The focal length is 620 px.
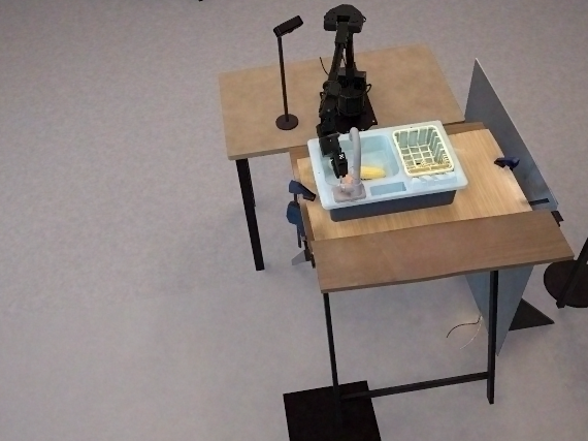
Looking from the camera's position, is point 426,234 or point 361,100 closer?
point 426,234

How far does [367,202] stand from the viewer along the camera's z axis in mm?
1625

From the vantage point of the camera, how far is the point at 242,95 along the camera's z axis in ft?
7.12

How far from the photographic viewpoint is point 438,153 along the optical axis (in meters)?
1.76

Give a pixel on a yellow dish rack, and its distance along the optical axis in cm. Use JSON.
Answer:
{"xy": [433, 168], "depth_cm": 168.3}

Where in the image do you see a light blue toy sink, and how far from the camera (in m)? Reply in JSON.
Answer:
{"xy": [397, 193], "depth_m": 1.626}

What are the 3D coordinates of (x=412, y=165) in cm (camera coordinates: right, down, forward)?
(33.2, -15.4, 175.1)

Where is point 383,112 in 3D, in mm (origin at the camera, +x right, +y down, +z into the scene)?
(296, -360, 2067)

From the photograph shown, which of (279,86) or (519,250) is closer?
(519,250)

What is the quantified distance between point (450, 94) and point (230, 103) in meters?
0.75

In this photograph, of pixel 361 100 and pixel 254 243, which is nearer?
pixel 361 100

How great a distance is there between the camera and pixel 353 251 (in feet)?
4.98

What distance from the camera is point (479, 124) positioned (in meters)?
1.92

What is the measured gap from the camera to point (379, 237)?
1541 millimetres

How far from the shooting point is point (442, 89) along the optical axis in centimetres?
212.3

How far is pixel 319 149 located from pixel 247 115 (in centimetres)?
43.7

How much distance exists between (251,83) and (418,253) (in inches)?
40.08

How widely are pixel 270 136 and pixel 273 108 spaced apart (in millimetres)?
140

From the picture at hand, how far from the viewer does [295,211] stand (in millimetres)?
1803

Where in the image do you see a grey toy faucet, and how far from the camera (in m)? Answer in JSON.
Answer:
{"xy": [356, 190], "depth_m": 1.600}
